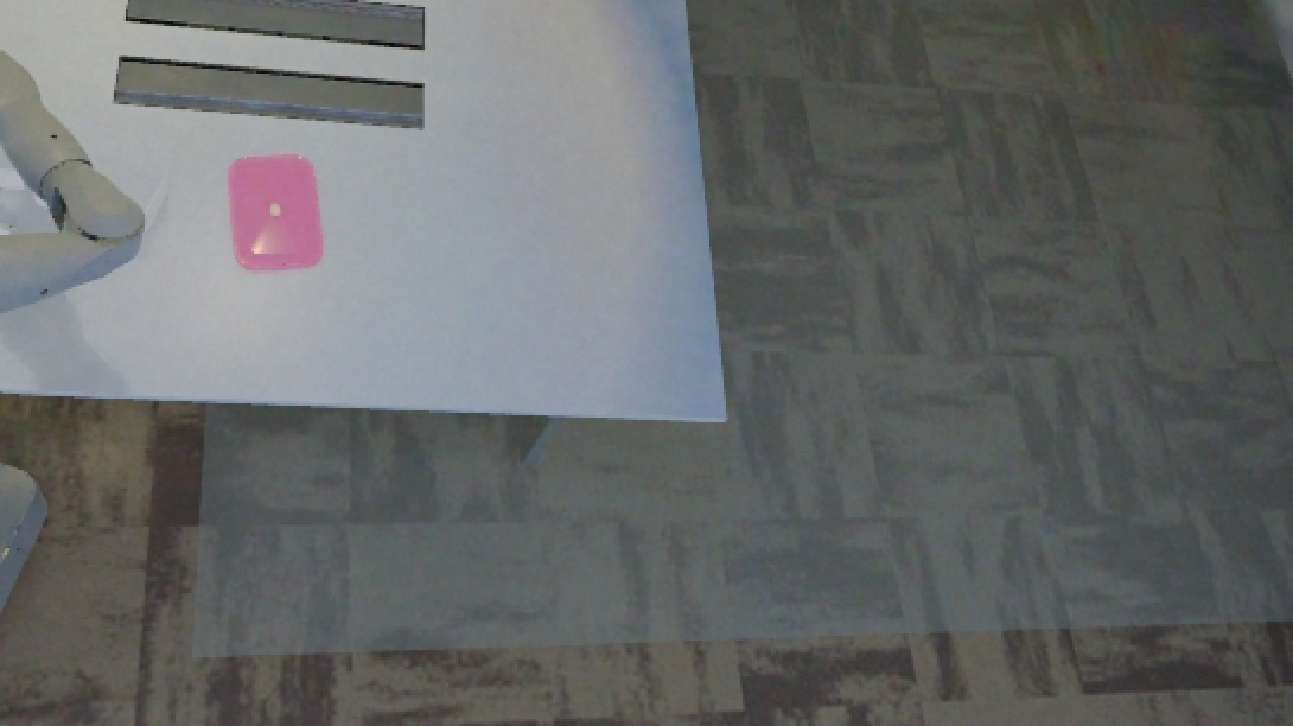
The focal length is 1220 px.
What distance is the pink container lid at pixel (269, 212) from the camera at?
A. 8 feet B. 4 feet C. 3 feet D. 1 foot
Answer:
A
